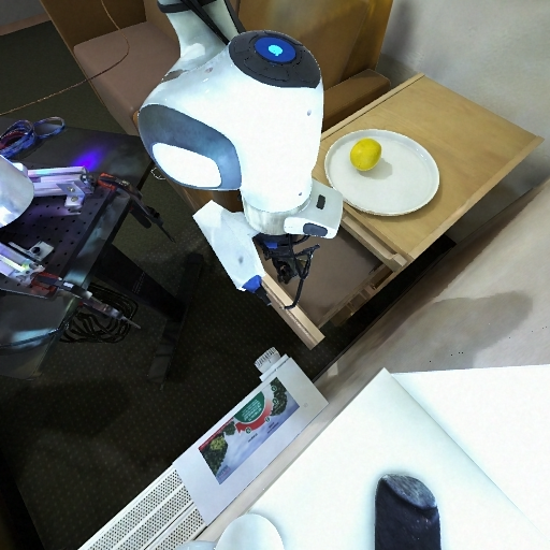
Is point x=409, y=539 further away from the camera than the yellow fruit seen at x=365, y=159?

No.

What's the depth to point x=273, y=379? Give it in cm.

52.4

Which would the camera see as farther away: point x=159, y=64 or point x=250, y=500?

point x=159, y=64

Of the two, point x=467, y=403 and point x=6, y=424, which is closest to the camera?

point x=467, y=403

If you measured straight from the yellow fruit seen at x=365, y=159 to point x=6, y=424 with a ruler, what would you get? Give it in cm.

164.3

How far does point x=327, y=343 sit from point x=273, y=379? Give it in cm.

66.1

